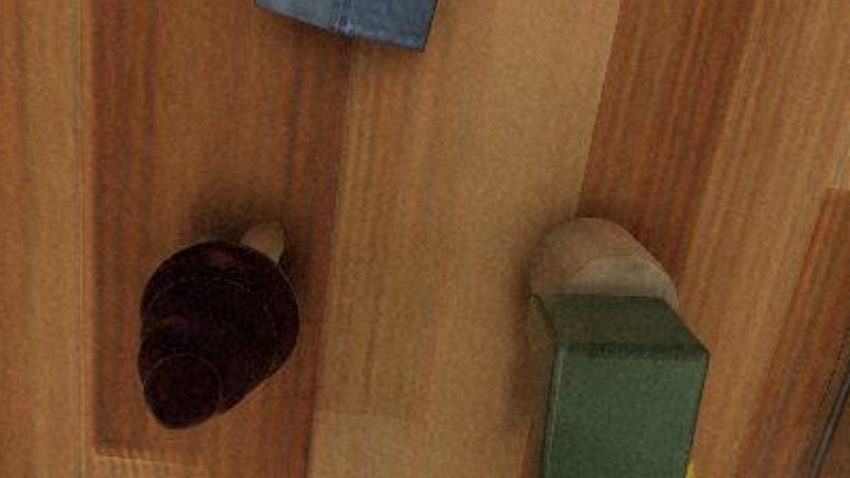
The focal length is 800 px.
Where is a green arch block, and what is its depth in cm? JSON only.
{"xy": [601, 383], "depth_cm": 15.1}
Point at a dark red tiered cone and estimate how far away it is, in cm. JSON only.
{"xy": [187, 364], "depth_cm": 13.8}
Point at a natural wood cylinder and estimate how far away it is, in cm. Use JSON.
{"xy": [571, 246], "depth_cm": 18.5}
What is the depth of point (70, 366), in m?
0.21
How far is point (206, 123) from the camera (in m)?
0.19
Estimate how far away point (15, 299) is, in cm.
20.5
